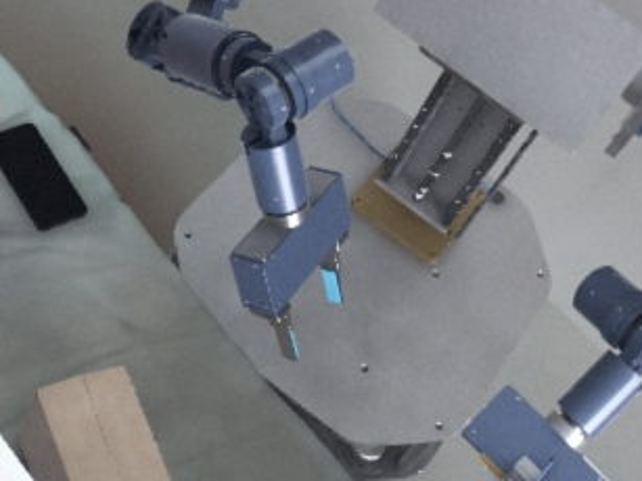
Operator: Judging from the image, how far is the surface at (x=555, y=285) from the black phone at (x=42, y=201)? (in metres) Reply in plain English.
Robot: Close to 1.25 metres.
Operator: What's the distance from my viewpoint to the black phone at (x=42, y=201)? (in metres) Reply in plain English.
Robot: About 1.77 metres from the camera.
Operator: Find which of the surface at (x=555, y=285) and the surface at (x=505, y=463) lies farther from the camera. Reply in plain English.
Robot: The surface at (x=555, y=285) is farther.
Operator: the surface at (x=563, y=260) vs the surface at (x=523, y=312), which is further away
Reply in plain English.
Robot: Probably the surface at (x=563, y=260).
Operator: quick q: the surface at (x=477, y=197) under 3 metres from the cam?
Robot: Yes.
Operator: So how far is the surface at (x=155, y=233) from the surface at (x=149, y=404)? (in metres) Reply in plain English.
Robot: I get 0.79 metres.
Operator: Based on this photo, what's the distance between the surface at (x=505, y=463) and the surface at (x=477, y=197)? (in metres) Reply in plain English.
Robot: That's roughly 0.83 metres.
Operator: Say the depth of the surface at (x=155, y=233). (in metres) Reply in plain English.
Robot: Looks like 2.42 metres.
